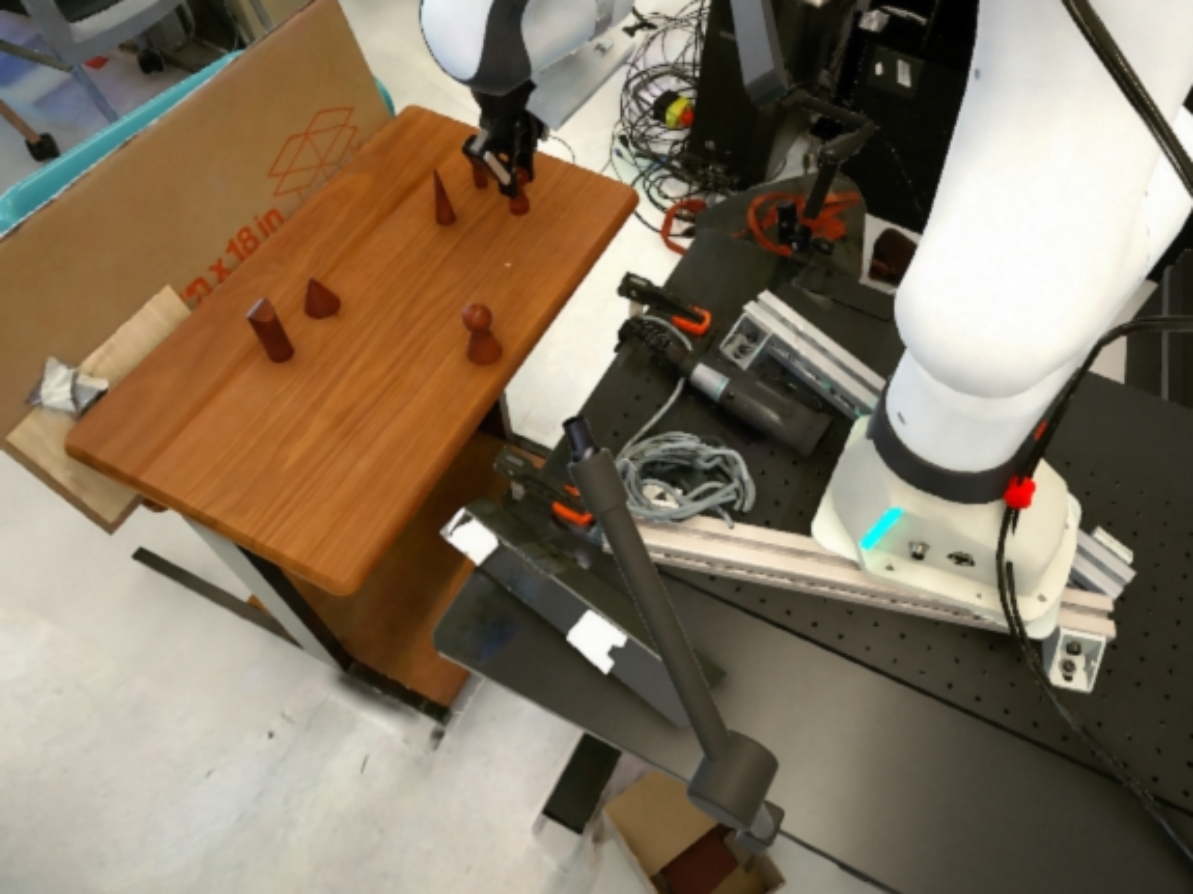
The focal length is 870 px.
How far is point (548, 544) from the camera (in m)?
0.833
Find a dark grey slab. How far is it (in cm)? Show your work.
Position in the image: (540, 588)
Edges: (560, 632), (603, 580)
Apparent span = √((603 - 560)² + (632 - 580)²) = 67 px
Physical span ≈ 6.2 cm
Distance = focal length · physical span / apparent span = 870 · 6.2 / 67 = 80.5 cm
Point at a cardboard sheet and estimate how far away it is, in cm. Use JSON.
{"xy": [231, 154], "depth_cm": 96.8}
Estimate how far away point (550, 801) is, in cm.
136.4
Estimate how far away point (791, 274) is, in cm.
104.5
